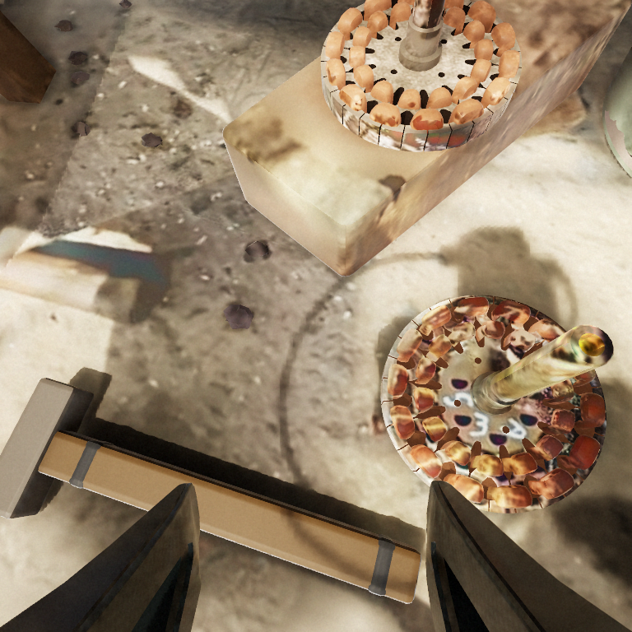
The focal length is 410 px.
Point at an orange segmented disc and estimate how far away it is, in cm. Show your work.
Pixel: (401, 77)
Endpoints: (321, 76), (519, 76)
Size in the image = 519 - 321 = 198 px
Real size ~ 11.9 cm
Distance = focal length * real size / size in the image = 410 * 11.9 / 198 = 24.6 cm
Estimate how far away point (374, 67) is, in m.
0.259
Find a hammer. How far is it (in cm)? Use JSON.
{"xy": [22, 462], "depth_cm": 24.3}
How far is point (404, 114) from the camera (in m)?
0.244
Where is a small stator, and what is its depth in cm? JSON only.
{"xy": [523, 380], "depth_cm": 19.1}
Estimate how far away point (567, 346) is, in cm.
15.2
